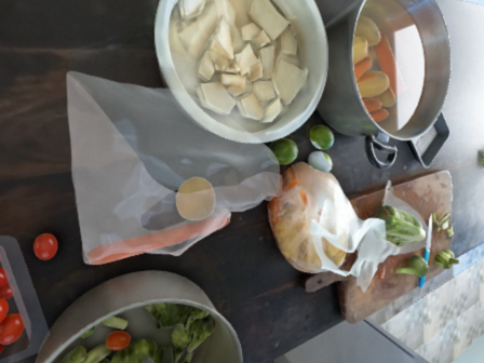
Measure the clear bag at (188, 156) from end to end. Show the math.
True span ≈ 22.2 cm
Endpoints: (71, 168), (269, 149)
Apparent span = √((269 - 71)² + (168 - 149)²) = 199 px
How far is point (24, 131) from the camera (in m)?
0.310
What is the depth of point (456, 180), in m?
0.742
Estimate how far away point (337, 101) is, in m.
0.428
